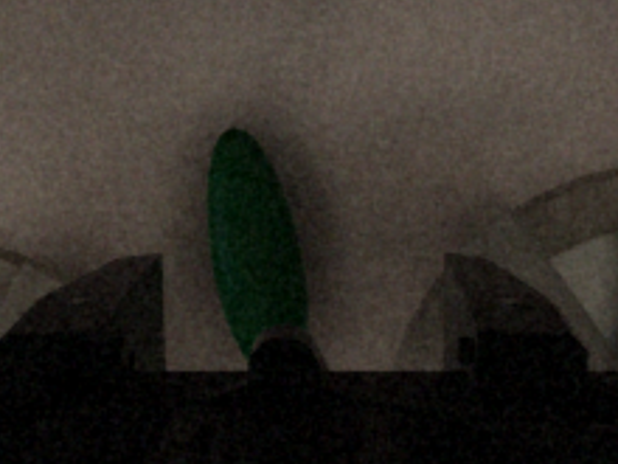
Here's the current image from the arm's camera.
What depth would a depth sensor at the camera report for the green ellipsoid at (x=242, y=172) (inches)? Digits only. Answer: 9
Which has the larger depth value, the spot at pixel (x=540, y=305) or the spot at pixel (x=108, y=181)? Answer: spot at pixel (x=108, y=181)
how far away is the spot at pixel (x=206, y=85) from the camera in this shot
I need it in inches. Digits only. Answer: 10
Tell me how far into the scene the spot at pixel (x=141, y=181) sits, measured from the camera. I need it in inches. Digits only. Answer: 10
